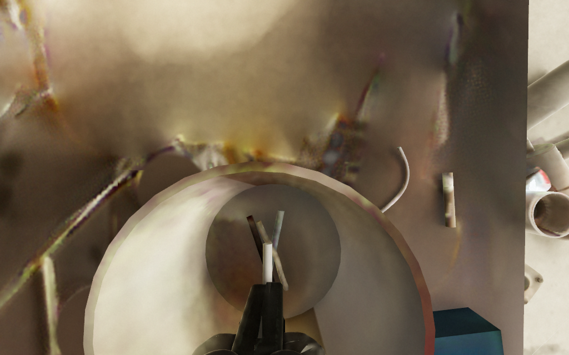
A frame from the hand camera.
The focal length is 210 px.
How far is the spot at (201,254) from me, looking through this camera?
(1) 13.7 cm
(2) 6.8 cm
(1)
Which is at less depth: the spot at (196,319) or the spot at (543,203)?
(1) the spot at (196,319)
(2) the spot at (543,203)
(1)
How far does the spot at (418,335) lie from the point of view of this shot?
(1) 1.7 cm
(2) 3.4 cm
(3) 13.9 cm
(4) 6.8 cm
(4)
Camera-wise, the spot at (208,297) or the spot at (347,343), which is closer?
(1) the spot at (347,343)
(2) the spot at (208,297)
(1)
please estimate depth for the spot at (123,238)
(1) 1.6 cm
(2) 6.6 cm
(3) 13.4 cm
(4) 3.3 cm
(2)
